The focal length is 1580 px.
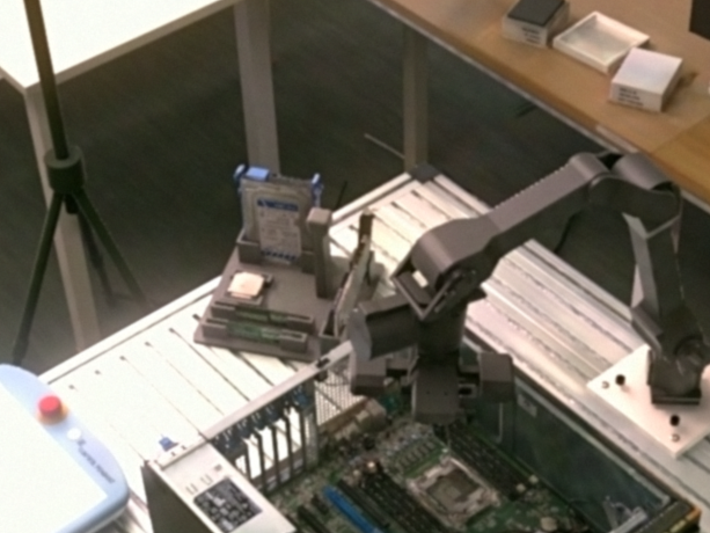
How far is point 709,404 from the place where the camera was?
2.02m

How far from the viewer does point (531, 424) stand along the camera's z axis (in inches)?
73.76

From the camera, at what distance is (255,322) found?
2.16m

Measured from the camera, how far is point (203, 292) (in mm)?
2217

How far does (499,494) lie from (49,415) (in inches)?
22.33

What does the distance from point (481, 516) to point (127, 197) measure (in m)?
1.97

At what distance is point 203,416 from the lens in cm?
204.6

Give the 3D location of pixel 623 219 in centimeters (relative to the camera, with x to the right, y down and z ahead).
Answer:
(60.9, -10.6, 356.2)

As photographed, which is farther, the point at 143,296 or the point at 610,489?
the point at 143,296

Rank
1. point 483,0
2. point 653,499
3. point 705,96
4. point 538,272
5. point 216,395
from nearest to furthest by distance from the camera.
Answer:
1. point 653,499
2. point 216,395
3. point 538,272
4. point 705,96
5. point 483,0

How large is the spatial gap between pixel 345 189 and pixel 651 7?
1042 millimetres

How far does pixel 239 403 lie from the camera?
6.758ft

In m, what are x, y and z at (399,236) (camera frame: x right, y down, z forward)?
(0.065, -0.043, 2.309)

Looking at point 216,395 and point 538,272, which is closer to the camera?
point 216,395

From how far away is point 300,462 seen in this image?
1.96m

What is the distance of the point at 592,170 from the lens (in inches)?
66.37

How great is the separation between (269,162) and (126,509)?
5.982 feet
